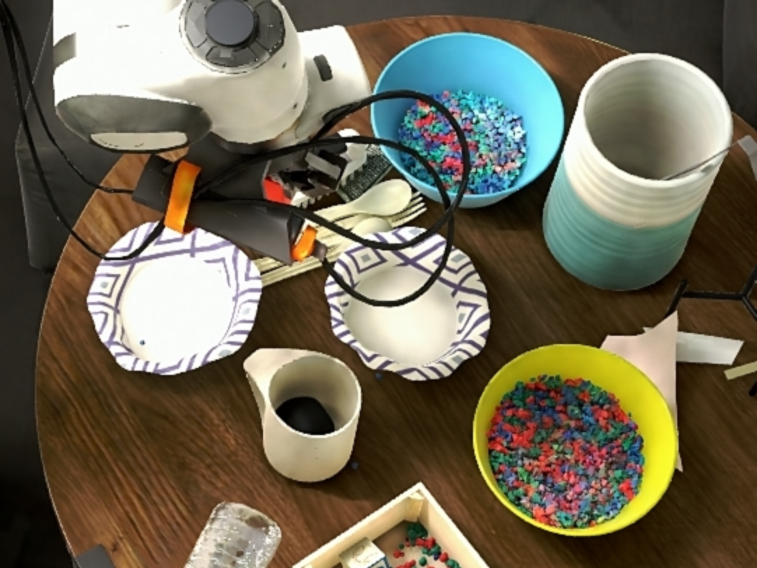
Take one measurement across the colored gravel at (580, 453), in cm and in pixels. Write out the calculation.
Physical size ≈ 13.8 cm
Opposite edges: (488, 442), (644, 462)
Size in the image = √((644 − 488)² + (462 − 442)²) = 157 px
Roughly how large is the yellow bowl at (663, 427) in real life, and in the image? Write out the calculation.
Physical size ≈ 17.4 cm
Opposite edges: (473, 439), (677, 439)
Size in the image = 677 − 473 = 204 px
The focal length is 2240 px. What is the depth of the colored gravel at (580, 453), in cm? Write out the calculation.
Depth = focal length × physical size ÷ size in the image = 2240 × 13.8 ÷ 157 = 196.9 cm
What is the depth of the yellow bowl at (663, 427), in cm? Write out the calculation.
Depth = focal length × physical size ÷ size in the image = 2240 × 17.4 ÷ 204 = 191.1 cm
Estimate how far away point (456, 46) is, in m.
2.08
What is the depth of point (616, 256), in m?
1.97
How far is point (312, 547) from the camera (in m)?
1.91
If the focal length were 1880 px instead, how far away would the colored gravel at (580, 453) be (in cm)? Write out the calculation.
Depth = focal length × physical size ÷ size in the image = 1880 × 13.8 ÷ 157 = 165.2 cm
